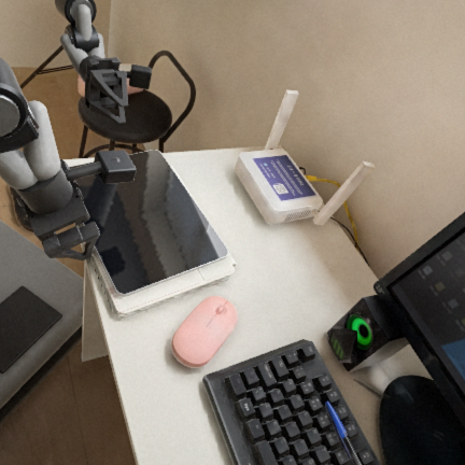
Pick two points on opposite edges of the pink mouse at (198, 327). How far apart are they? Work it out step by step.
Actual size ≈ 5.7 cm
Edges: (186, 317), (221, 345)
Size in the image = sqrt((221 - 186)^2 + (345 - 317)^2) = 45 px
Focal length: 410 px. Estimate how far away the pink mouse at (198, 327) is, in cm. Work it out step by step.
Depth = focal length * actual size / size in the image = 410 * 5.7 / 45 = 51.9 cm
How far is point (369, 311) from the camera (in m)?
0.507
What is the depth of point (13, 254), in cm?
119.7
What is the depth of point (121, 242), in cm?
58.2
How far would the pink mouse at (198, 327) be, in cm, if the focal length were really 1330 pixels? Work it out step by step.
Depth = focal length * actual size / size in the image = 1330 * 5.7 / 45 = 168.5 cm
